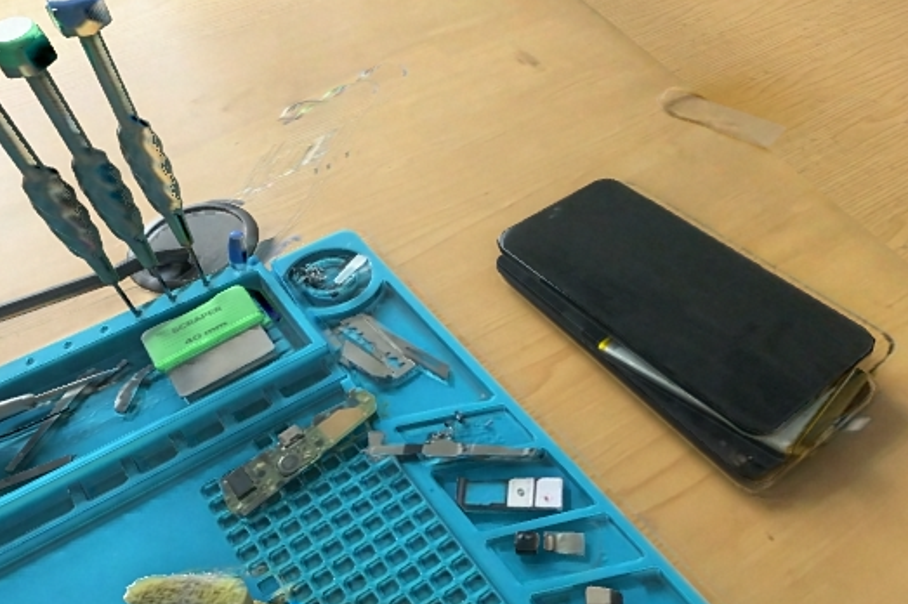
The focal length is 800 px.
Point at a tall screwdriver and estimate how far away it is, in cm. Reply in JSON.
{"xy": [19, 51], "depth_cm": 24.2}
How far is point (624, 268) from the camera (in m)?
0.349
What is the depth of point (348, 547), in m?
0.276
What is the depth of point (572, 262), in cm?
35.2
